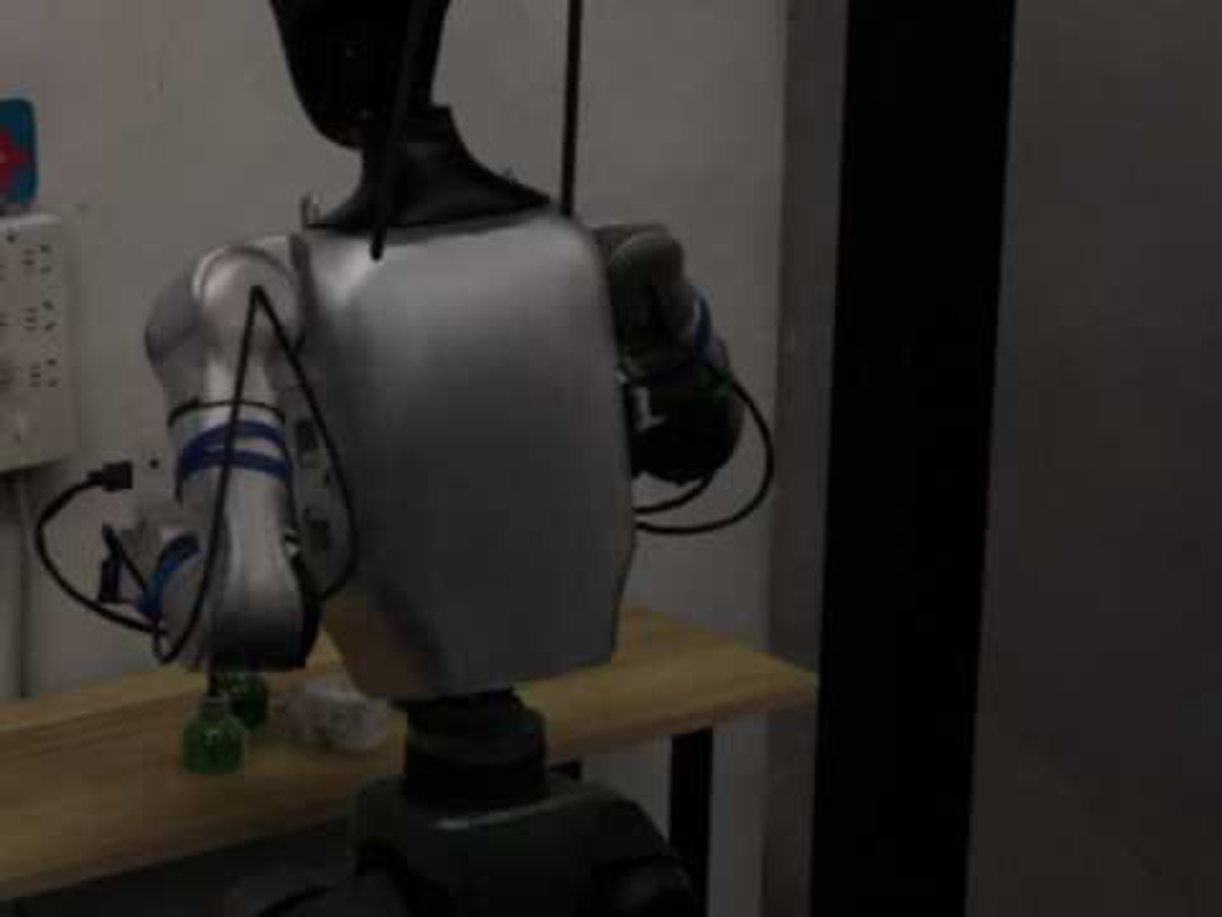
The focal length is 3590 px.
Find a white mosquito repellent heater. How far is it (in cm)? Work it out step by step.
Location: (322, 704)
Edge pixels: (285, 713), (386, 713)
Size in the image = 386 - 285 = 101 px
Real size ≈ 7.5 cm
Distance = focal length · real size / size in the image = 3590 · 7.5 / 101 = 266.6 cm
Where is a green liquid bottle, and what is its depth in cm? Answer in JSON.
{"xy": [215, 750], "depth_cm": 245.8}
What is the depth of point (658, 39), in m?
2.857
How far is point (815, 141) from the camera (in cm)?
293.4
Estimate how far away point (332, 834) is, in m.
2.831
